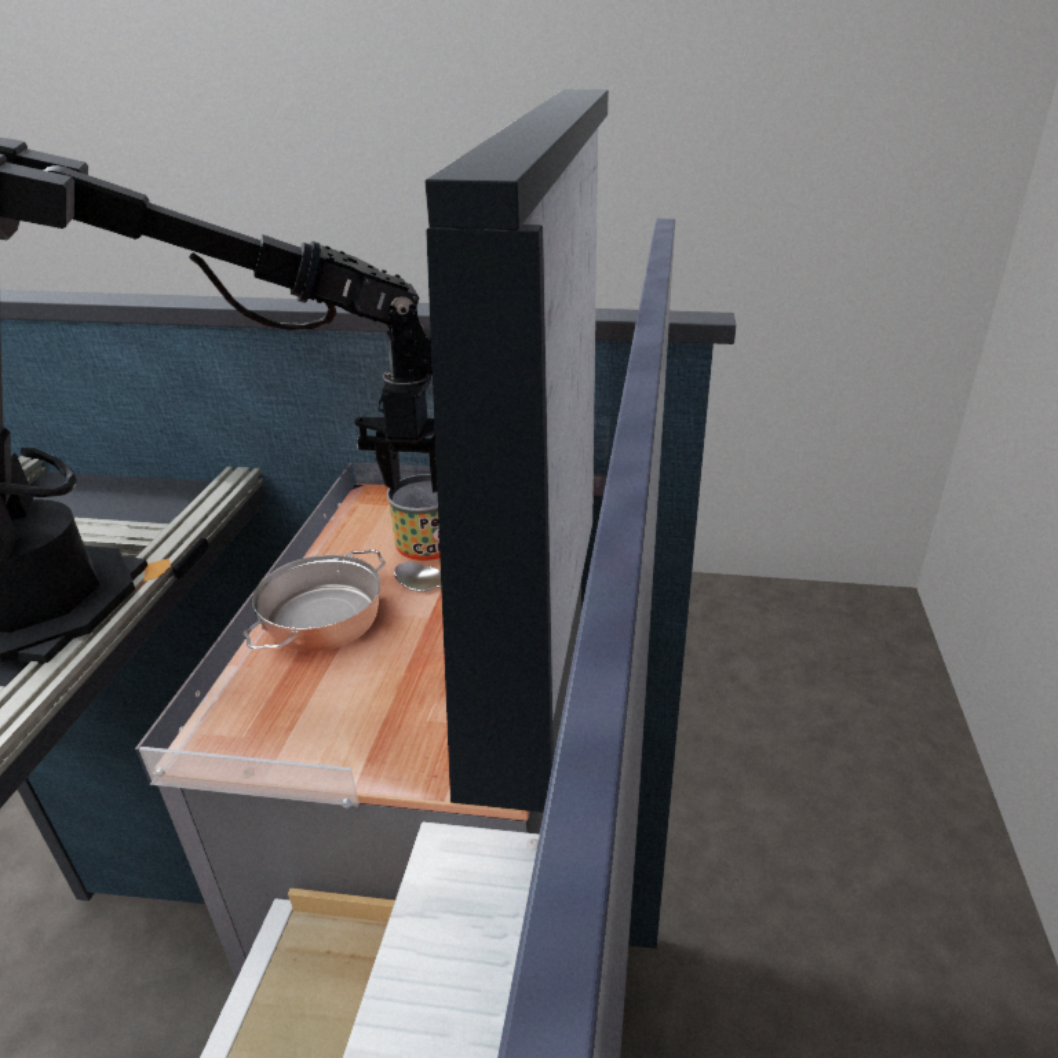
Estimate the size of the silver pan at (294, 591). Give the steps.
Physical span ≈ 10.6 cm
Opposite edges: (255, 610), (380, 596)
Apparent span = √((380 − 255)² + (610 − 596)²) = 126 px
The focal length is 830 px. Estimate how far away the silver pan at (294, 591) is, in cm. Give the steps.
Depth = focal length × physical span / apparent span = 830 × 10.6 / 126 = 69.8 cm
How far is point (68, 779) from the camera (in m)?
1.295
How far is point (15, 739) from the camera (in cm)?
60.7
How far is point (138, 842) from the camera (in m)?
1.368
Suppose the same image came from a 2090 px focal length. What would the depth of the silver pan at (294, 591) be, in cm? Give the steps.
Depth = focal length × physical span / apparent span = 2090 × 10.6 / 126 = 175.8 cm
